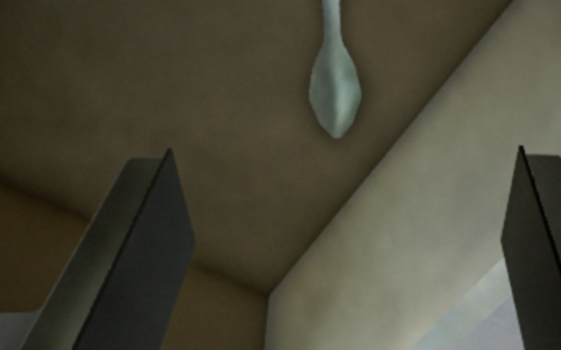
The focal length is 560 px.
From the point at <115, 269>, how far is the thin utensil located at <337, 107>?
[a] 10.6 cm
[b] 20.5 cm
[b] 20.5 cm
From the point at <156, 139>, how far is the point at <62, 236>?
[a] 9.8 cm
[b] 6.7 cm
[b] 6.7 cm
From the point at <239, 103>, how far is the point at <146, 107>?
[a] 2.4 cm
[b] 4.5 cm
[b] 4.5 cm
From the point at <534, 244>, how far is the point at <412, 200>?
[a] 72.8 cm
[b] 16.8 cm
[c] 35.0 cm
[b] 16.8 cm
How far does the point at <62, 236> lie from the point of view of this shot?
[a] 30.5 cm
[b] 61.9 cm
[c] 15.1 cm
[a] 30.5 cm
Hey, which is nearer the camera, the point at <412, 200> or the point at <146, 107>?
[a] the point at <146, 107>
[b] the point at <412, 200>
[b] the point at <412, 200>
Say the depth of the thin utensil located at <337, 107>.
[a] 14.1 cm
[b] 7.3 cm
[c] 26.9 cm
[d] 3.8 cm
[c] 26.9 cm
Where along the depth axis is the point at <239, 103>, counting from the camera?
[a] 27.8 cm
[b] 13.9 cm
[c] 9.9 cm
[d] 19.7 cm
[a] 27.8 cm
